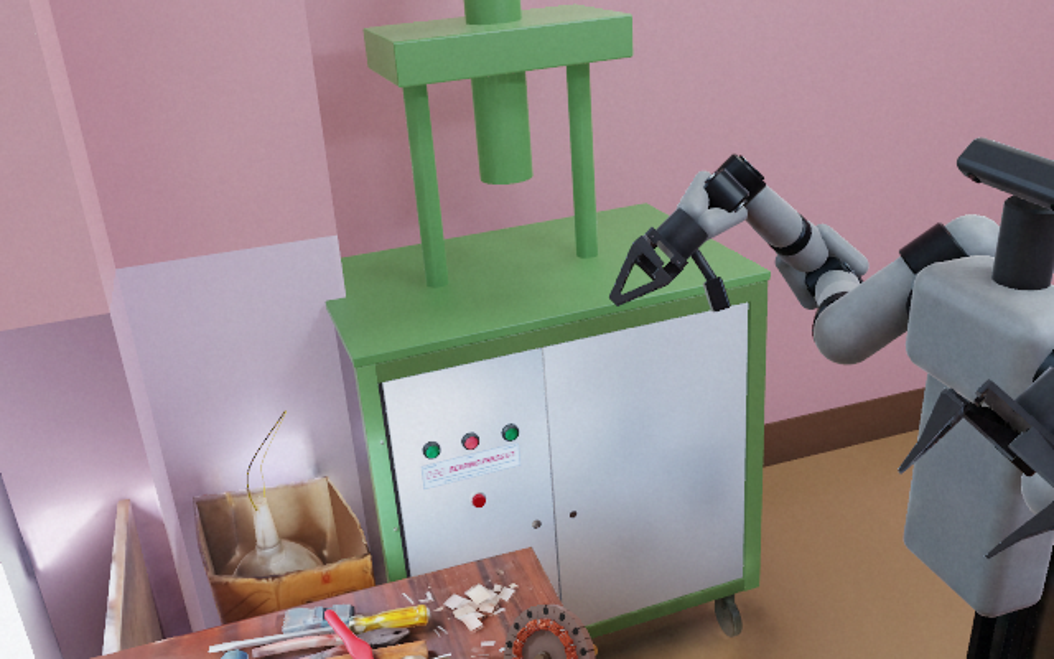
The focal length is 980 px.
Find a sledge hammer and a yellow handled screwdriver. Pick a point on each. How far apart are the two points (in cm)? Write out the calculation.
Sledge hammer: at (420, 651), depth ≈ 130.8 cm
Yellow handled screwdriver: at (414, 618), depth ≈ 136.9 cm
Offset across the image ≈ 3.0 cm
Depth offset = 136.9 - 130.8 = 6.1 cm
Distance = √(offset across the image² + depth offset²) = √(3.0² + 6.1²) = 6.8 cm
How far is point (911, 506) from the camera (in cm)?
127.9
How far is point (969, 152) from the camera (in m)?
1.089
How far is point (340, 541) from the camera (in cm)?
216.5
